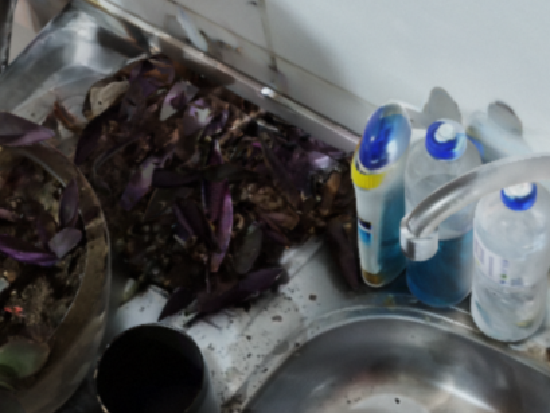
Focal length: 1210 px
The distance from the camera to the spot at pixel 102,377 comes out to 39 inches.
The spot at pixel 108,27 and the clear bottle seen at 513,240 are 21 inches apart.
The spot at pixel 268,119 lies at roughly 46 inches from the camera.
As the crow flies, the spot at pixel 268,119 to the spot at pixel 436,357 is 11 inches.
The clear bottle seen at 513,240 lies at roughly 35 inches from the camera.
